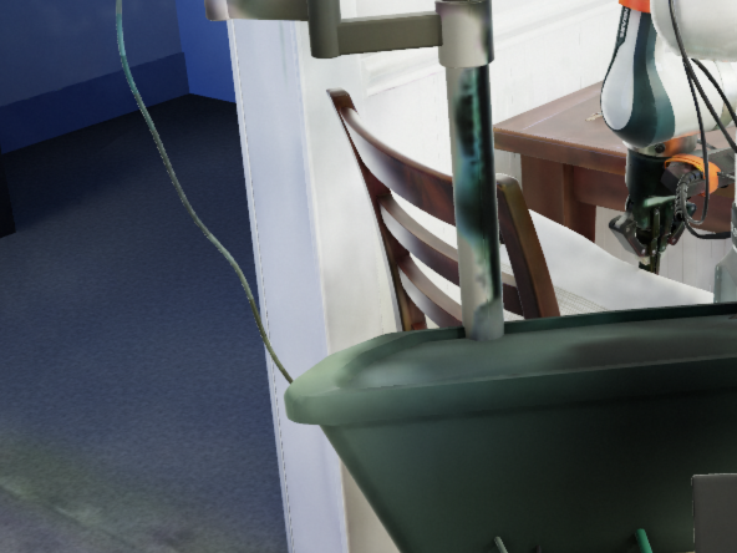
<question>The chair at x=370, y=153 from the surface at x=501, y=160, distance, in meters?</question>
<answer>0.67 meters.</answer>
<question>Tell me which of the surface at x=596, y=34 and the chair at x=370, y=153 sits nearer to the lens.</question>
<answer>The chair at x=370, y=153.</answer>
<question>How far is the surface at x=219, y=414 from me, looking through this camera, in meters?</question>
<answer>3.13 meters.</answer>
<question>Depth estimate for the surface at x=641, y=212, please. [meters]</question>
<answer>1.79 meters.</answer>
<question>Is the surface at x=501, y=160 farther from the camera than the surface at x=11, y=376? Reply YES or NO.</question>
<answer>NO.</answer>
<question>Am I right that the surface at x=235, y=552 is closer to the camera than the surface at x=598, y=382, or not? Reply YES or NO.</question>
<answer>NO.</answer>
<question>In the actual world, the surface at x=596, y=34 is how far from the surface at x=641, y=212, in meters?</question>
<answer>0.80 meters.</answer>
